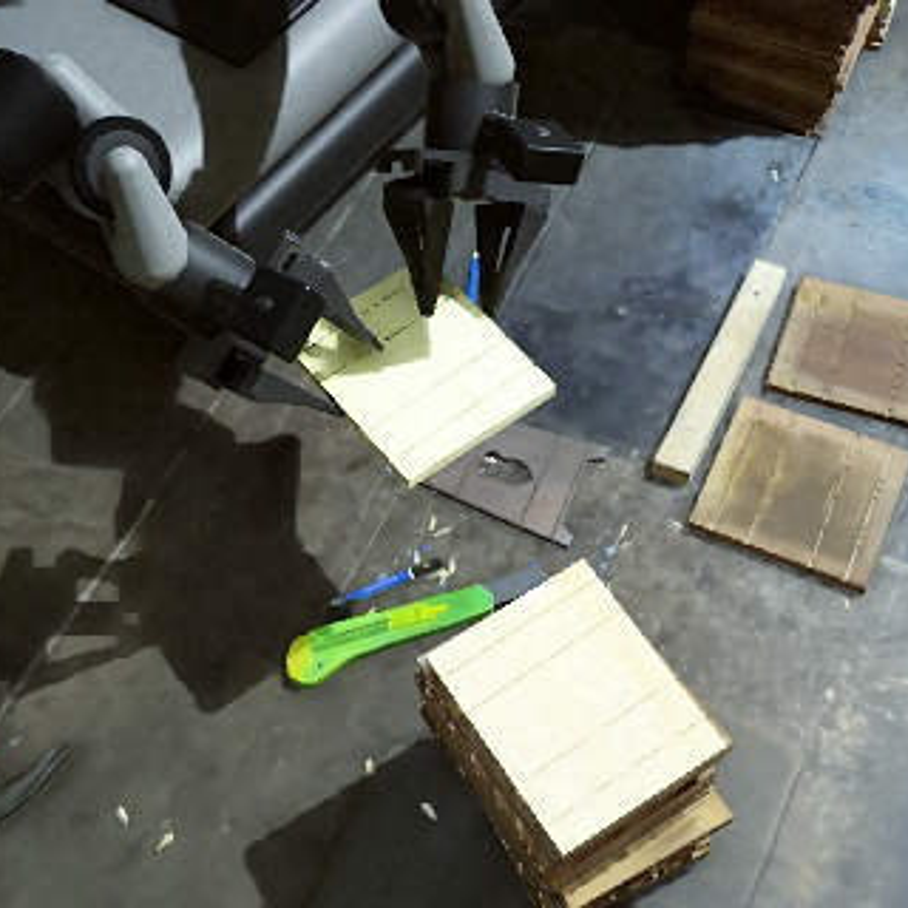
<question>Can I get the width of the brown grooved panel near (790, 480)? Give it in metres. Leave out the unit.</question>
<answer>0.135</answer>
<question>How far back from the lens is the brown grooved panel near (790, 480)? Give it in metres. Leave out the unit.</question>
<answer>1.021</answer>
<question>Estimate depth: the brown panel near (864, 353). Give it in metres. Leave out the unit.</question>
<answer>1.080</answer>
